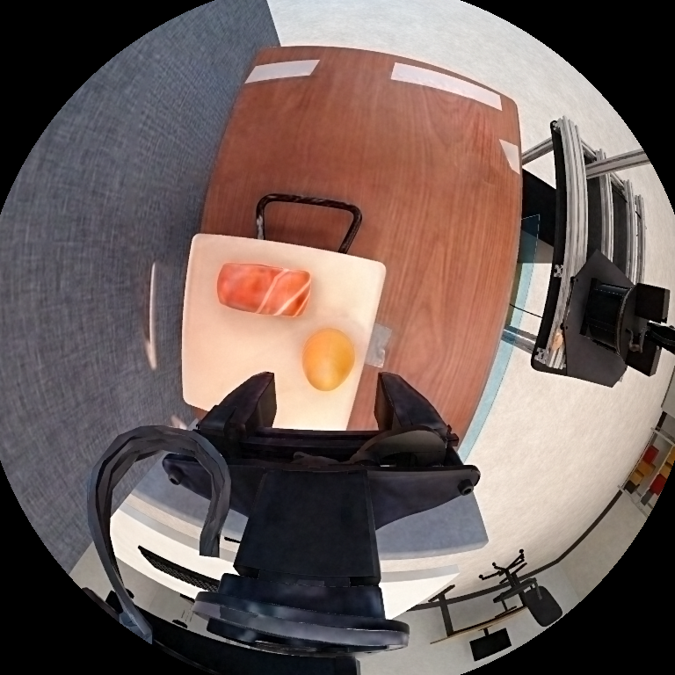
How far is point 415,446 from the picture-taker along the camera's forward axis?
66 mm

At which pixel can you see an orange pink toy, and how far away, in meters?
(270, 293), 0.136 meters

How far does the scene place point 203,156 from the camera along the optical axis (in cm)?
20.4

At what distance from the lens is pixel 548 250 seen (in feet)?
1.417

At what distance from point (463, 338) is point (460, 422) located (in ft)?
0.390

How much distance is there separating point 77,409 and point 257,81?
411 millimetres

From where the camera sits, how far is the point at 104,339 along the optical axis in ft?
0.457

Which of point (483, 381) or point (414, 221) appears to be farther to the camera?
point (483, 381)

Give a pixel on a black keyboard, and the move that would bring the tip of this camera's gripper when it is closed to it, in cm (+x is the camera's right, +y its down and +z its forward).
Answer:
(206,585), offset (-33.8, 62.6, 22.3)

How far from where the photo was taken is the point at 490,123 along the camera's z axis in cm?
19.4

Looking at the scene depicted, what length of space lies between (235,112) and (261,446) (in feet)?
1.172

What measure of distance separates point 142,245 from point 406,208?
10.47 inches

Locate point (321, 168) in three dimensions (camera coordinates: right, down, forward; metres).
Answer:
(-0.018, -0.183, 0.224)

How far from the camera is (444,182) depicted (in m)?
0.223

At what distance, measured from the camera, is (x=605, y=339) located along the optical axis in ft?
0.638

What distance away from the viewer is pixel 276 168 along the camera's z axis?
22.4 cm

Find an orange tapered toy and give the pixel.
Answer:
[330, 350]

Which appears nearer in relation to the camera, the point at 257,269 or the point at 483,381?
the point at 257,269

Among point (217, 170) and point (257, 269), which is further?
point (217, 170)

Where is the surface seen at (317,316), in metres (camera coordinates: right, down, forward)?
(-0.013, -0.014, 0.165)
